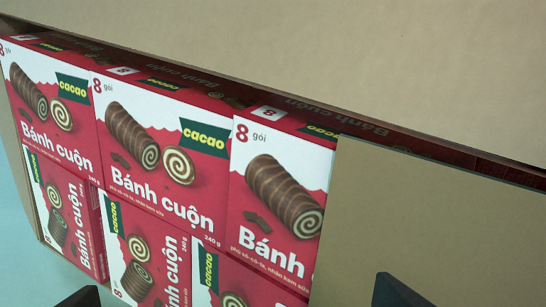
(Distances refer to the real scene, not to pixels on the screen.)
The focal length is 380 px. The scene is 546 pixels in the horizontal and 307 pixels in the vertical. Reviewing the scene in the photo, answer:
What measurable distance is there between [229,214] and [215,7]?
12.0cm

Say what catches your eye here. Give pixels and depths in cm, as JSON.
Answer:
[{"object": "snack box", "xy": [148, 256], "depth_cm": 30.2}]

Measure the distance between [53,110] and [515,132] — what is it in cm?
30.4

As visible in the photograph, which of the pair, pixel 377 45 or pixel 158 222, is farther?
pixel 158 222

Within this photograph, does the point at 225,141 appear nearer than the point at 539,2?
No

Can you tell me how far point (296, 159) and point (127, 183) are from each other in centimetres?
15.0

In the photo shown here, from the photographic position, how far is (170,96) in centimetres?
23.0

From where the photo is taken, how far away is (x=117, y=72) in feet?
0.845

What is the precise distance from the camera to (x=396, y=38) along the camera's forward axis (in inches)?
6.39

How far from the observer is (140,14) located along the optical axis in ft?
0.752

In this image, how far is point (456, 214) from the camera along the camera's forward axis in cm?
15.8

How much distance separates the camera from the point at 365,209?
0.178 m

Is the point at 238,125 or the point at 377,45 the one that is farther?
the point at 238,125

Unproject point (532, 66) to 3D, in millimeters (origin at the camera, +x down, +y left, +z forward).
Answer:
(-32, -96, 141)

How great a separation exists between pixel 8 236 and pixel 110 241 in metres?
0.316

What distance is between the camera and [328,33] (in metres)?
0.176

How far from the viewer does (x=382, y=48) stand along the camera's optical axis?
6.51 inches

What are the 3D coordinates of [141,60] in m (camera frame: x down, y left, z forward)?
(-0.072, 0.101, 0.295)
